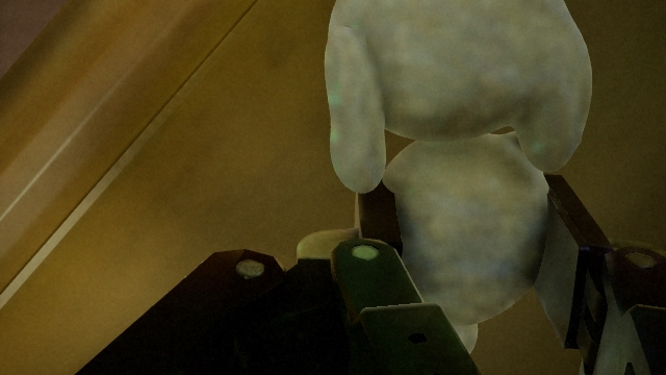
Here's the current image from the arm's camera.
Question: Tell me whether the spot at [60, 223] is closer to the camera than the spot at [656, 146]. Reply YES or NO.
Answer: YES

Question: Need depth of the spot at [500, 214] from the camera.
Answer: It's roughly 14.9 cm from the lens.

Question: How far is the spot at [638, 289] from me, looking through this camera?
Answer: Somewhere near 12.0 cm.

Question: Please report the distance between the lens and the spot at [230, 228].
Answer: About 20.9 cm.

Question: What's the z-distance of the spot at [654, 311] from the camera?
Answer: Roughly 10.6 cm from the viewpoint.

